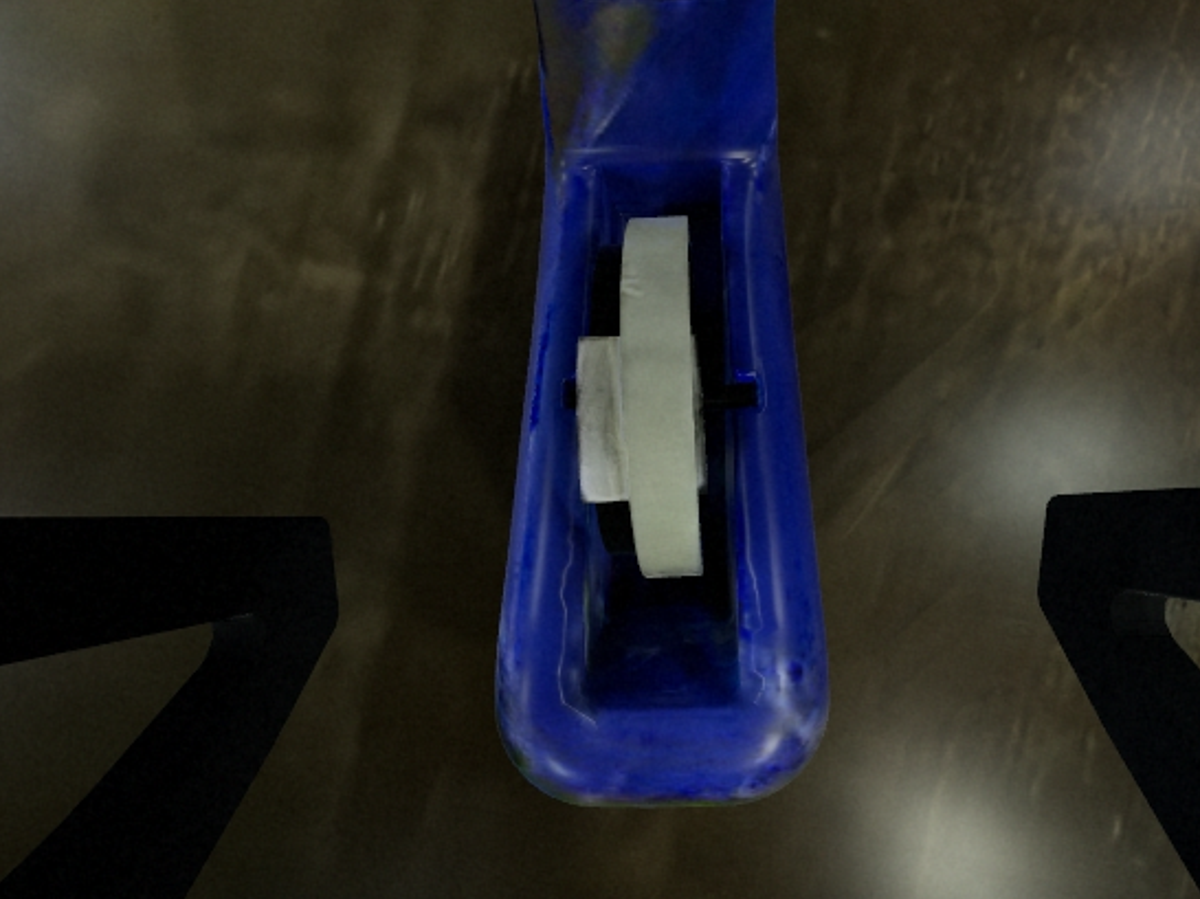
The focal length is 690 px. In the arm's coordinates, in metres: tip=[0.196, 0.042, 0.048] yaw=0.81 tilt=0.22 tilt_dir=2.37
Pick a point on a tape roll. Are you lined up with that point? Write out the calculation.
Tape roll: pixel (645, 376)
Going straight down, the gripper lands at: (687, 511)
Offset right in the picture ≈ -0.009 m
Offset up in the picture ≈ 0.025 m
Picture right, in the arm's axes = (cos(yaw), sin(yaw)) = (cos(0.81), sin(0.81)) = (0.689, 0.724)
Picture up, in the arm's axes = (-sin(yaw), cos(yaw)) = (-0.724, 0.689)
Move = offset right * picture right + offset up * picture up = -0.009 * (0.689, 0.724) + 0.025 * (-0.724, 0.689) = (-0.024, 0.011) m
Goal = tip + move = (0.196, 0.042) + (-0.024, 0.011) = (0.172, 0.053) m
Length of the move = sqrt((-0.024)^2 + 0.011^2) = 0.026 m
Lined up (within 0.02 m)? 0.026 >= 0.02, so no
